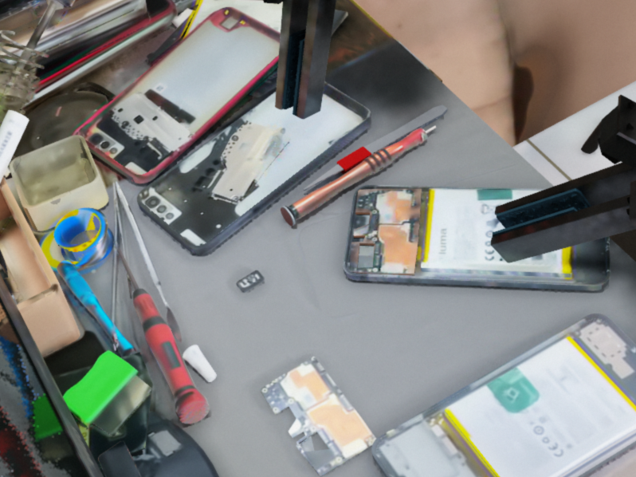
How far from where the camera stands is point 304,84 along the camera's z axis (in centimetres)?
71.5

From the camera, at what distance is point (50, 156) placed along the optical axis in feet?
2.454

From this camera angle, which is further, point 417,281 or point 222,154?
point 222,154

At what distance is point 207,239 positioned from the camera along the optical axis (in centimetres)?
70.2

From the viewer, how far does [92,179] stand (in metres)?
0.745

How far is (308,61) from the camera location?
0.705m

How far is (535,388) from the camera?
0.599m

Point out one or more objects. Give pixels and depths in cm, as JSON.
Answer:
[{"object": "red-rimmed phone back cover", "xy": [161, 92], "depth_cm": 78.8}, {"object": "phone motherboard", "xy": [307, 396], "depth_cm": 62.0}]

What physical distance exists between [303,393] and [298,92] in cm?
20.8

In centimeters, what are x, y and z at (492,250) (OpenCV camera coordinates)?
(10.4, 0.7, 66.2)

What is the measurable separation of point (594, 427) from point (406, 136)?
243mm

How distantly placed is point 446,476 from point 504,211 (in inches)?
6.50

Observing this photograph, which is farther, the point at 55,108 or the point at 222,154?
the point at 55,108

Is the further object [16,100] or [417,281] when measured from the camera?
[16,100]

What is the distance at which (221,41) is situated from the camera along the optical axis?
0.811 metres

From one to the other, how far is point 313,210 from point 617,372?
0.212 meters

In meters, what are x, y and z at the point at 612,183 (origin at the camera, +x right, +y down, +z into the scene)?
(0.162, -0.030, 0.620)

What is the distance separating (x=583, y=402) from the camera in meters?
0.591
